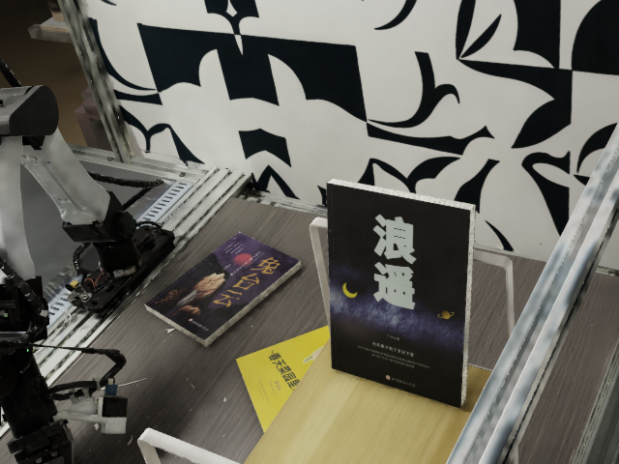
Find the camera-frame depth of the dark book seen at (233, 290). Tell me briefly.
About 1329 mm.
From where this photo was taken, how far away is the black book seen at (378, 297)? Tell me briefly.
The depth is 827 mm.
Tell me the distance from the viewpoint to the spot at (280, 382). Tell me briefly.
About 1163 mm from the camera.
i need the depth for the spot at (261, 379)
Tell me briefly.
1173 mm, roughly.
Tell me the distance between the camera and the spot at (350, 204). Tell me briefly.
Roughly 803 mm from the viewpoint.
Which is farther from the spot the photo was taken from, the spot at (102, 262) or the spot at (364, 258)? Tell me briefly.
I think the spot at (102, 262).
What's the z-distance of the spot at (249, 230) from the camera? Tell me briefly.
I'd say 1468 mm.
